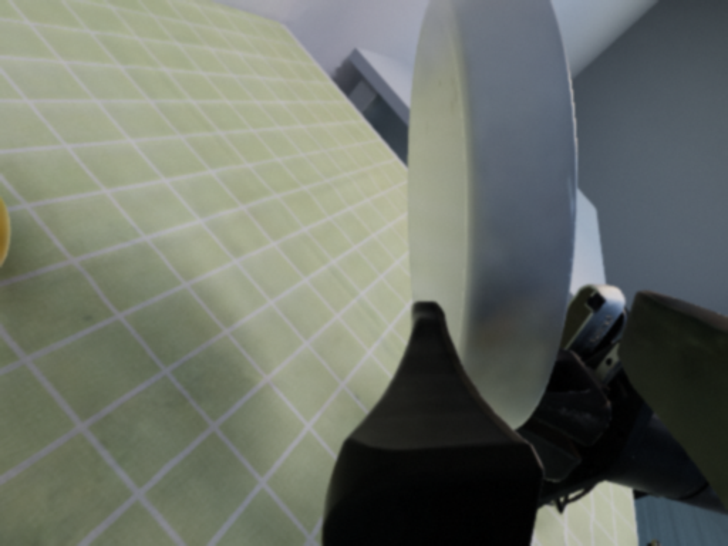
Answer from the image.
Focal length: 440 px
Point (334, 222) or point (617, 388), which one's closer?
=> Pretty sure it's point (617, 388).
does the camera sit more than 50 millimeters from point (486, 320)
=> Yep.
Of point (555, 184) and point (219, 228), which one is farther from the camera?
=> Point (219, 228) is deeper.
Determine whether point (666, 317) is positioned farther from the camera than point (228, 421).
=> Nope.
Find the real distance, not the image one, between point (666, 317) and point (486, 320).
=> That's roughly 41 millimeters.
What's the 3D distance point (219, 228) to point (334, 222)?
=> It's about 139 millimeters.
